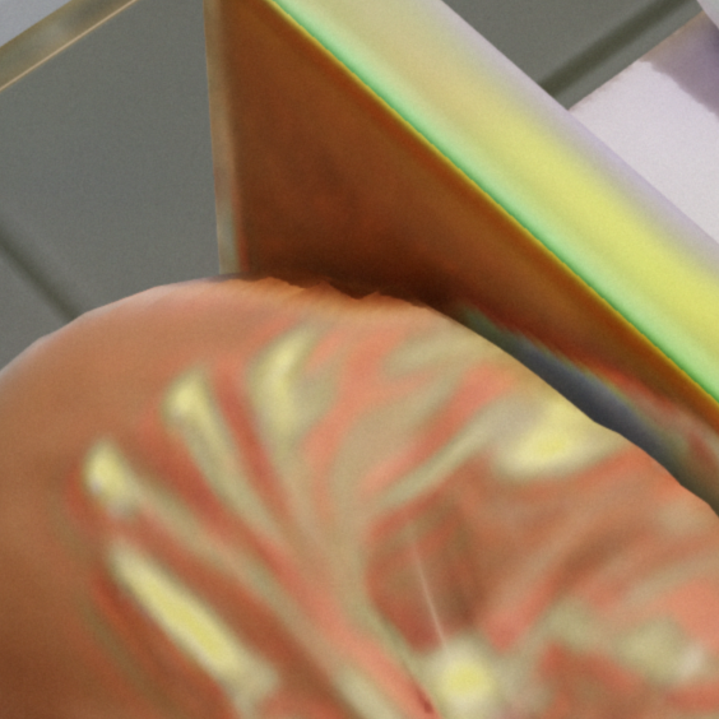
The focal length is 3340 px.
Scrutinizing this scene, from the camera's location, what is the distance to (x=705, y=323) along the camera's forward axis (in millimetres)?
381

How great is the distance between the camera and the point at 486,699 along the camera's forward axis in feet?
1.215

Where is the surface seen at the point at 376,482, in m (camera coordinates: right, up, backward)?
(0.002, -0.014, -0.383)

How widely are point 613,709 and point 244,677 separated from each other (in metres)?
0.047

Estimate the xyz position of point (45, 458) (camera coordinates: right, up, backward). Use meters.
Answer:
(-0.038, -0.012, -0.408)

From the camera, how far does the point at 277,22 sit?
1.334 ft

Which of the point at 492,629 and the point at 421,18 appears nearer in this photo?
the point at 492,629

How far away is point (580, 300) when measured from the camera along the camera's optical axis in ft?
1.269

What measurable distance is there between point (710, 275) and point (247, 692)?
0.235 ft

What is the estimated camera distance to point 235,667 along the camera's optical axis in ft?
1.268

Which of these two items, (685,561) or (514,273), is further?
(514,273)

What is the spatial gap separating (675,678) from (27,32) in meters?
0.119

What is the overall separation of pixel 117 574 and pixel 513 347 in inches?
2.21

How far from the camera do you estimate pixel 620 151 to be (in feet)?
1.569

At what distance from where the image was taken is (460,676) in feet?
1.218

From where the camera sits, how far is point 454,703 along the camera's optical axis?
0.370m

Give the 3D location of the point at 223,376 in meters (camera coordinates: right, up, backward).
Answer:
(-0.016, -0.002, -0.401)

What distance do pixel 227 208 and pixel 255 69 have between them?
4.0cm

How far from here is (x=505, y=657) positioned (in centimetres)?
37.0
